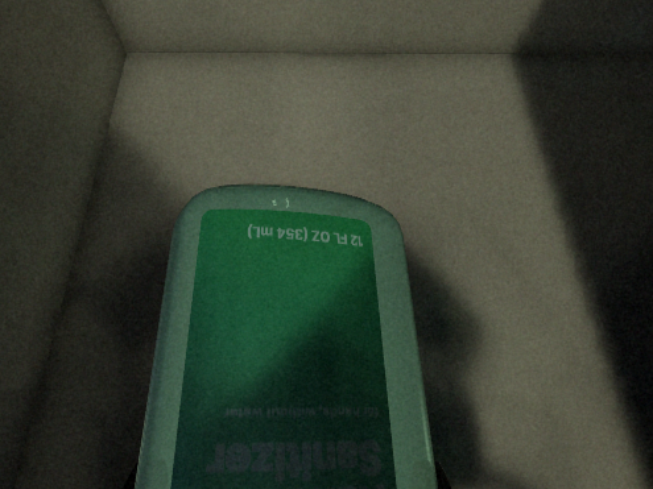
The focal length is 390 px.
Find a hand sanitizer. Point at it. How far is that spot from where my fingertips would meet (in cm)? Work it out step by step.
Where the fingertips would meet: at (291, 469), depth ~ 11.2 cm
Hand sanitizer: at (333, 484), depth ~ 8.2 cm
Forward = object depth - fingertip depth = 8.2 - 11.2 = -3.0 cm
Right of the fingertips ~ 0.9 cm
Down from the fingertips ~ -1.6 cm
Total distance = sqrt(forward**2 + right**2 + down**2) = sqrt((-3.0)**2 + 0.9**2 + (-1.6)**2) = 3.5 cm
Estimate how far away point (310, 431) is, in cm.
8.5
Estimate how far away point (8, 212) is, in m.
0.14
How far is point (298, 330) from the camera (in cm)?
9.5
